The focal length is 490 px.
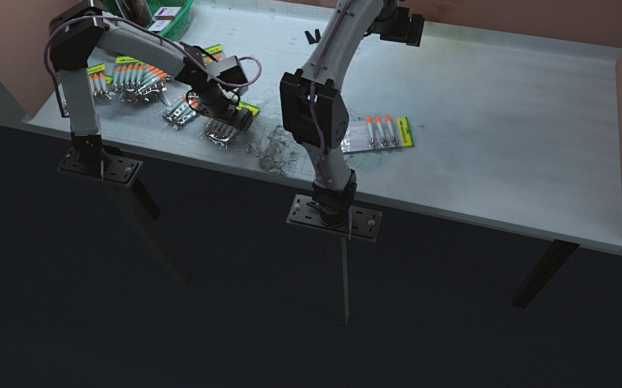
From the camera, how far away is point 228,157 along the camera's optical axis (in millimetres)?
1273

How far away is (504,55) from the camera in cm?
139.9

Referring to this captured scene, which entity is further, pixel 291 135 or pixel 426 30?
pixel 426 30

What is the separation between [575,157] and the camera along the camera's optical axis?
3.921ft

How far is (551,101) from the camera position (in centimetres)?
129.6

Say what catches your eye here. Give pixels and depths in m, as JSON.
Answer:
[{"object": "bagged jig pack", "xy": [120, 80], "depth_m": 1.341}, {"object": "clear jar", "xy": [130, 11], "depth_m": 1.511}, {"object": "green plastic basket", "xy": [186, 9], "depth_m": 1.473}]

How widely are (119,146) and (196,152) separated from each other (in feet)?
0.766

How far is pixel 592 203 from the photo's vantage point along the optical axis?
1123mm

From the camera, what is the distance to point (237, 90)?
124.1 cm

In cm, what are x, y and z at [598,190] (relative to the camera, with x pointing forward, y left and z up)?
(114.0, -67.7, 0.8)

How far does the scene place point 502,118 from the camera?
4.190ft

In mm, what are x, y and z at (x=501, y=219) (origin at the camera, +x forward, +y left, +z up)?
(1119, -439, -59)

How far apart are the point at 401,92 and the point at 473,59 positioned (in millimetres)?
249

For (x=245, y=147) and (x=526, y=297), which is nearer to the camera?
(x=245, y=147)

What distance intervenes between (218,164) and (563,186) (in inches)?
33.37

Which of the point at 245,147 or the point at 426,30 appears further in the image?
the point at 426,30

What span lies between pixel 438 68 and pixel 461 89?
10.0 centimetres

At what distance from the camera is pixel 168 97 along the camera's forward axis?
4.616 ft
